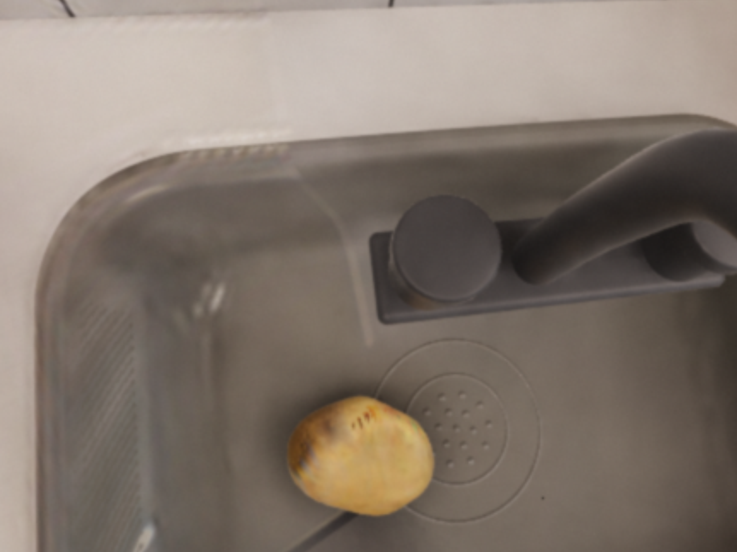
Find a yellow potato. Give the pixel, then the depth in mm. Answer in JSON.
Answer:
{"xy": [358, 472], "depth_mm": 213}

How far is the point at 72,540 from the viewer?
17.9cm

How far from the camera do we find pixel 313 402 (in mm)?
244

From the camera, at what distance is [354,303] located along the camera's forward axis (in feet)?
0.83

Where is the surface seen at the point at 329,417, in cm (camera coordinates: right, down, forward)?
(-1.2, 4.6, 22.0)

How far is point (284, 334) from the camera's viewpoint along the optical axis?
24.8 centimetres

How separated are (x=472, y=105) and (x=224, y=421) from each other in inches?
5.48

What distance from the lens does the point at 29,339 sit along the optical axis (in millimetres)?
191

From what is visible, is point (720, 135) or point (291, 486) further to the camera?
point (291, 486)

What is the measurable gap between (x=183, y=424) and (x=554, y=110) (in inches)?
6.59

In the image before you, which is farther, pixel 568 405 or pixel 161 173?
pixel 568 405

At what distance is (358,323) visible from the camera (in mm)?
251

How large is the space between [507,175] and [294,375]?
0.10 meters

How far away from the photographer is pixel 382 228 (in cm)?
25.3

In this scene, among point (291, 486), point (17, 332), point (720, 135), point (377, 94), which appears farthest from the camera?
point (291, 486)

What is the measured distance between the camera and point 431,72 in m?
0.21

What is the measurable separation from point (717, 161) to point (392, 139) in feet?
0.39

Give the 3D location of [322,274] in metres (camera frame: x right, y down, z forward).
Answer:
(-0.017, -0.001, 0.253)
